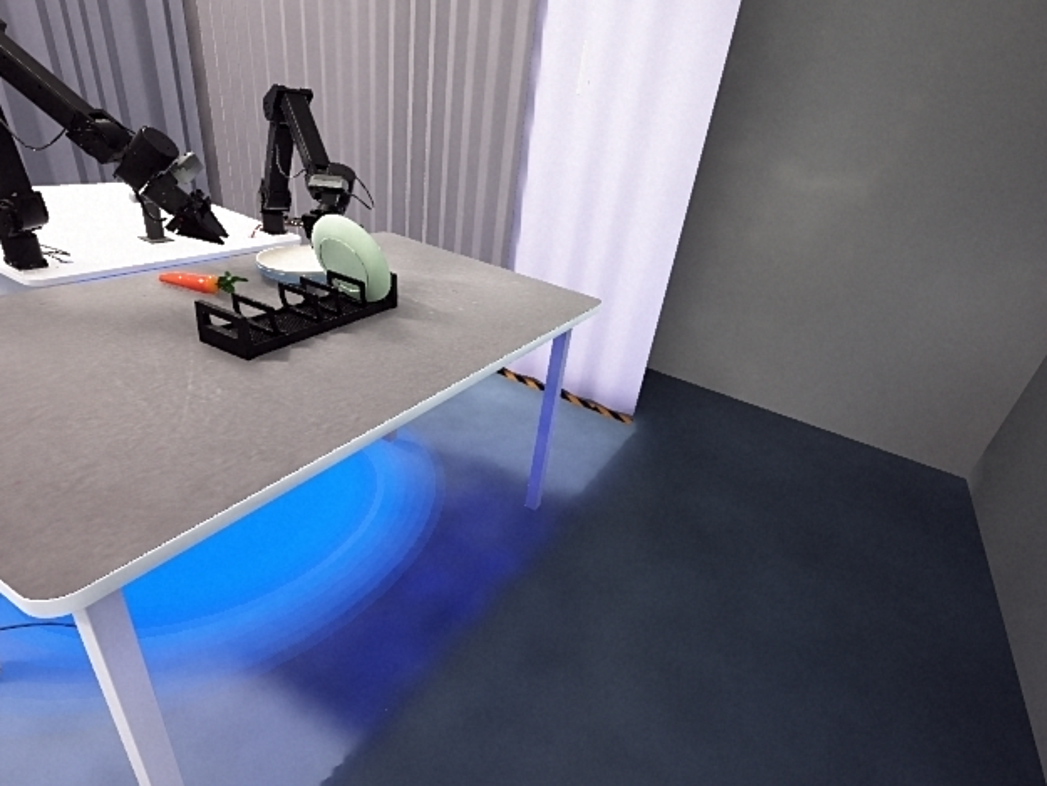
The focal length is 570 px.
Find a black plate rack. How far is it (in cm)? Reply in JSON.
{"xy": [299, 317], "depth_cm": 116.4}
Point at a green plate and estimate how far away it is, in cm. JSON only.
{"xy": [362, 263], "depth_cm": 117.5}
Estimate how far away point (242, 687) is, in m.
1.274
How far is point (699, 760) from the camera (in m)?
1.303
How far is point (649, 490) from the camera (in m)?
2.191
